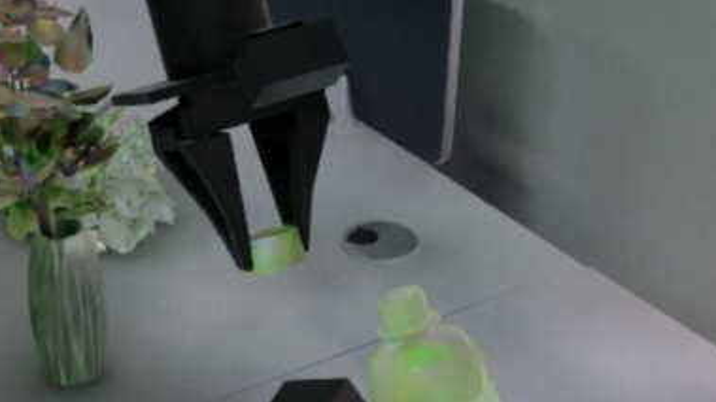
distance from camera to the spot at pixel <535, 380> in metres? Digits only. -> 1.06
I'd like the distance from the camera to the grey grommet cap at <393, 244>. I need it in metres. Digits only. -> 1.22
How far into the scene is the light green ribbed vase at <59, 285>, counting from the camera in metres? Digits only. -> 0.99
